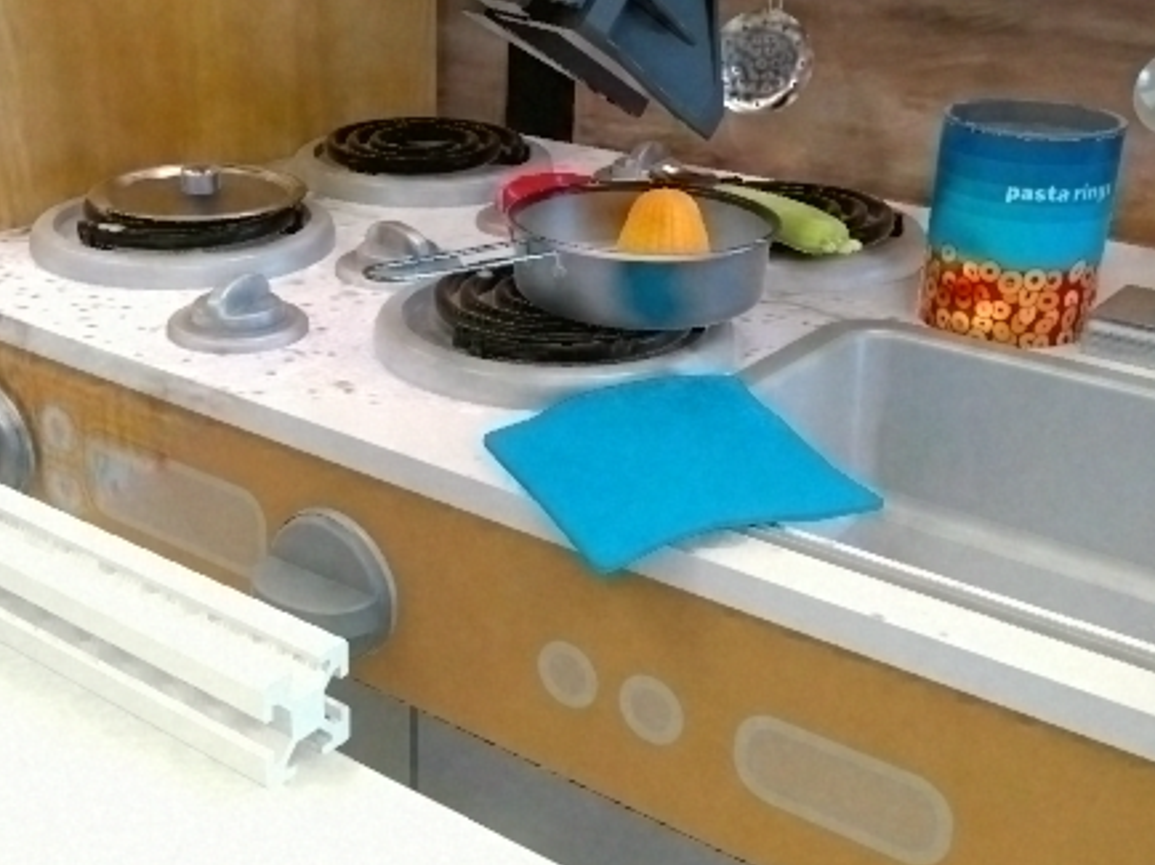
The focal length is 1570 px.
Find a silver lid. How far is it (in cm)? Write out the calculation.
Location: (184, 192)
Endpoints: (91, 191), (308, 191)
Span in pixels = 308 - 91 = 217 px
Real span ≈ 9.7 cm
Depth = focal length × real span / span in pixels = 1570 × 9.7 / 217 = 70.2 cm
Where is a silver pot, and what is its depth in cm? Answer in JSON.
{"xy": [658, 291], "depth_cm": 53.3}
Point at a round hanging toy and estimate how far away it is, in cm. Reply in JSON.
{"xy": [789, 41], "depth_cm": 74.3}
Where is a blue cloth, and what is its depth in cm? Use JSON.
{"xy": [632, 467], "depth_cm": 46.8}
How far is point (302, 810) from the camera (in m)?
0.254
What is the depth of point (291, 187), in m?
0.710
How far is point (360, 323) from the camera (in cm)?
60.8
